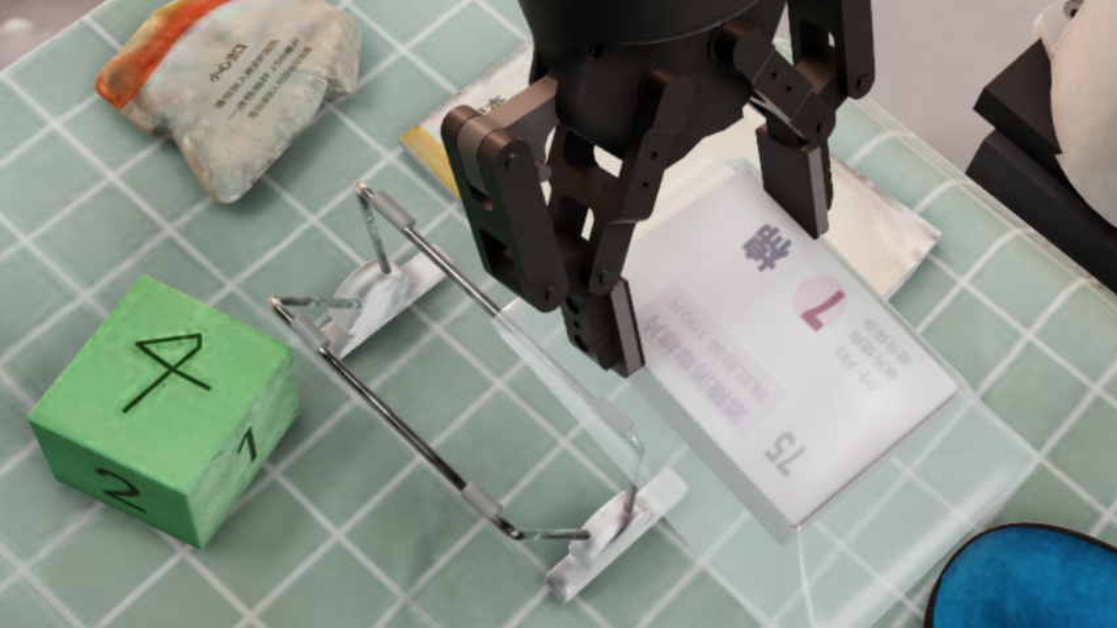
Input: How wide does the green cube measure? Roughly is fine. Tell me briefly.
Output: It's about 9 cm across.
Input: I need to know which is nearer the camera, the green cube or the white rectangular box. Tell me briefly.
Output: It's the white rectangular box.
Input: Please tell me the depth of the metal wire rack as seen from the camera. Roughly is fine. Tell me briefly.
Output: Depth: 67 cm.
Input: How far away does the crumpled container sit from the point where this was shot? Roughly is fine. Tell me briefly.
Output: Depth: 77 cm.
